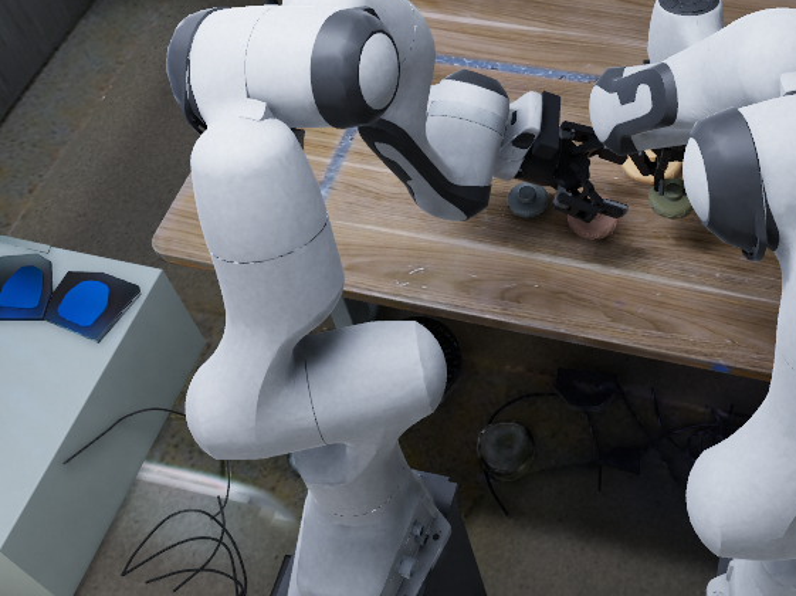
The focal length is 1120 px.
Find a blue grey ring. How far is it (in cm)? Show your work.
Location: (528, 202)
Opposite edges: (507, 195), (547, 206)
Span in pixels = √((547 − 507)² + (206 − 195)²) = 41 px
Actual span ≈ 6.1 cm
Depth = focal length × actual span / span in pixels = 1120 × 6.1 / 41 = 166.6 cm
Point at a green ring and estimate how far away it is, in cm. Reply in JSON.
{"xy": [673, 207], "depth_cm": 152.4}
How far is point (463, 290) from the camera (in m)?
1.580
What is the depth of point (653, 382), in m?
2.437
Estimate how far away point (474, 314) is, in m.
1.555
